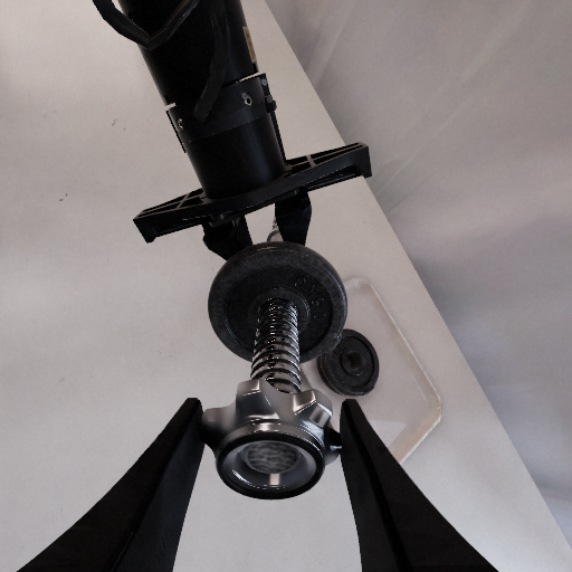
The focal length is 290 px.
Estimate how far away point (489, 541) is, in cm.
42.5
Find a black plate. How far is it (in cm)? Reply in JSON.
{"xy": [238, 298], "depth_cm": 18.5}
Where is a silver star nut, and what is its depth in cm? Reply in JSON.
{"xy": [306, 409], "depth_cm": 9.9}
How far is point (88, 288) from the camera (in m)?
0.343
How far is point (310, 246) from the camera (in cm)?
49.7
